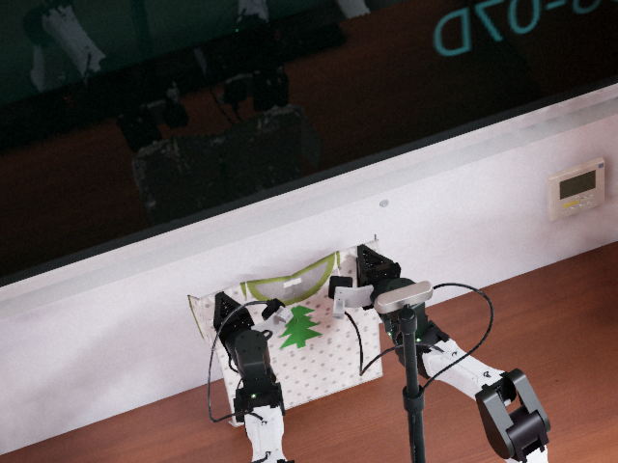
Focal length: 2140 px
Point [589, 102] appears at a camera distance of 4.2 m.
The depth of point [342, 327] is 4.0 m.
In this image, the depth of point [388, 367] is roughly 4.2 m.
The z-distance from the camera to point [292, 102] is 3.9 m.
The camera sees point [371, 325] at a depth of 4.1 m.
